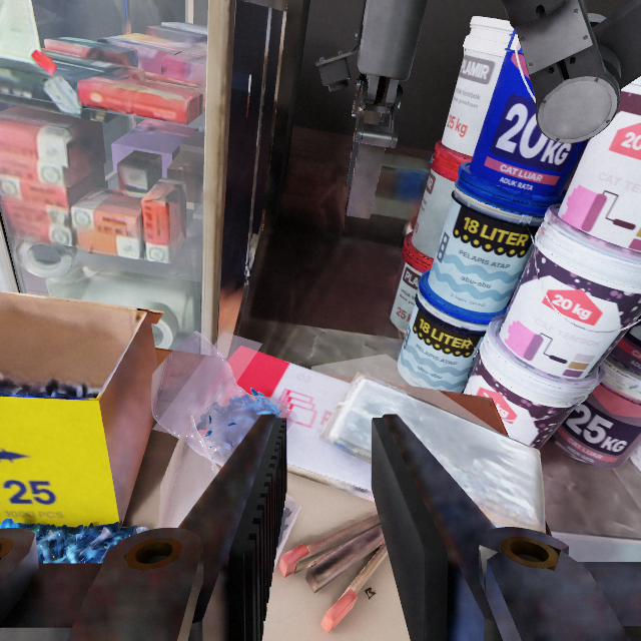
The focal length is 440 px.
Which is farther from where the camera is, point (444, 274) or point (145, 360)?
point (444, 274)

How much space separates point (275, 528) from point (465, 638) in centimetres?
4.7

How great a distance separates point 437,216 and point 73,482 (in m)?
1.556

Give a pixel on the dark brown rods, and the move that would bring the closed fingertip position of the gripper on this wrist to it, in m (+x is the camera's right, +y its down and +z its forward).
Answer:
(367, 540), offset (0.027, 0.102, 0.158)

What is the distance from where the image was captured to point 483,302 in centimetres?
135.2

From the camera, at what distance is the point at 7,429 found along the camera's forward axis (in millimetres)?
213

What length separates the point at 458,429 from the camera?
0.368 meters

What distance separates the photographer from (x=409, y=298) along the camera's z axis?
1.815 m

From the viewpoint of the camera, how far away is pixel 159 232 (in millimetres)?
767

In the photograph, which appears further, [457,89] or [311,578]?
[457,89]

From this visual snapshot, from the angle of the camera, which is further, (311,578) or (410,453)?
(311,578)

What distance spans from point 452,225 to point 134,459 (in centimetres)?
121.3

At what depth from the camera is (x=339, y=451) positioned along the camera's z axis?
337 millimetres

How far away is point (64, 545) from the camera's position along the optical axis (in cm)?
25.0

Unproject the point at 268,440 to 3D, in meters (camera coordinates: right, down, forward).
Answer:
(-0.012, 0.028, 0.102)

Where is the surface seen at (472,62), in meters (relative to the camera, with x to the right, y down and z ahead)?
(0.477, -0.811, 1.385)

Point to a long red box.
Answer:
(128, 102)

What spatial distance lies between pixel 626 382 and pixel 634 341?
0.407ft

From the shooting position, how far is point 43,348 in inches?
12.05
